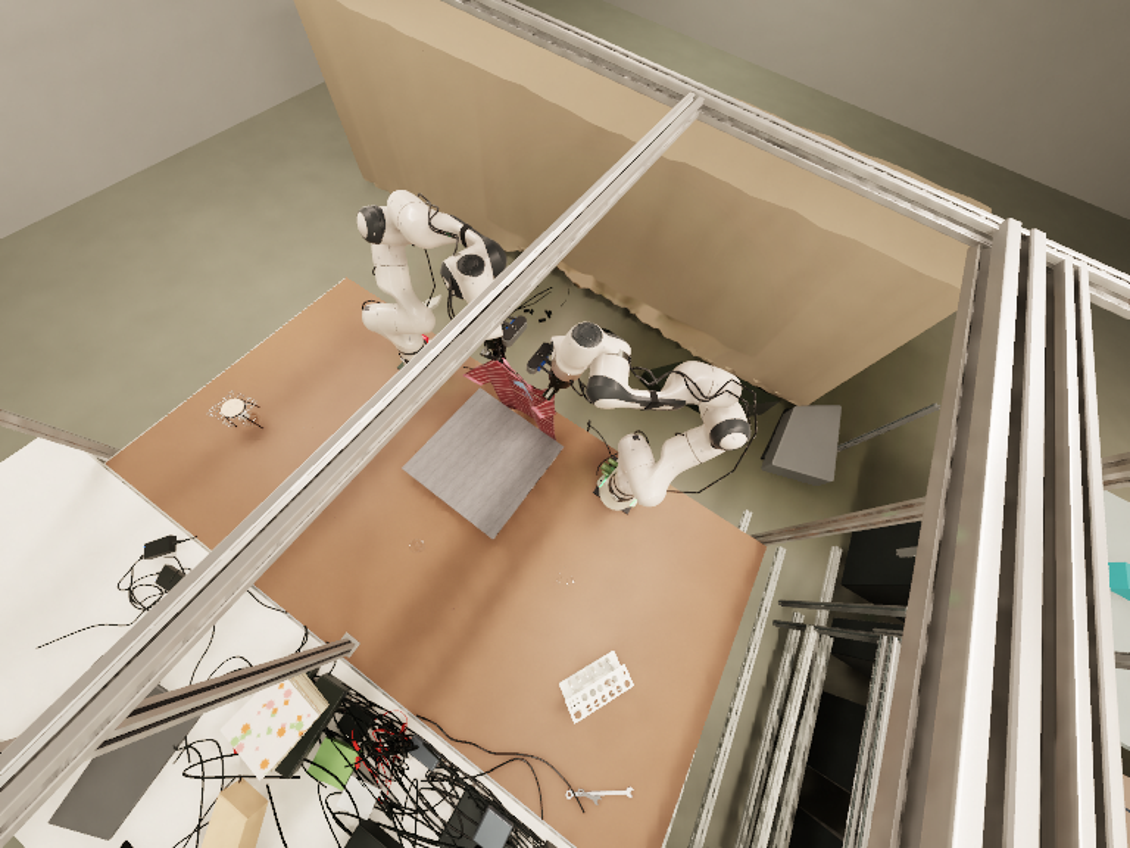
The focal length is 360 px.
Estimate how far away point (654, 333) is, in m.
2.847
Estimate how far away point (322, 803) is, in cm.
106.9
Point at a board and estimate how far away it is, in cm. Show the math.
Position in the image: (483, 454)
Opposite edges: (447, 504), (517, 413)
Apparent size = sqrt((517 - 447)^2 + (504 - 413)^2) = 115 px
Real size: about 46.1 cm
Depth = focal length * real size / apparent size = 360 * 46.1 / 115 = 144.3 cm
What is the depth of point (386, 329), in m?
1.335
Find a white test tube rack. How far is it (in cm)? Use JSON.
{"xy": [593, 675], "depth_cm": 126.4}
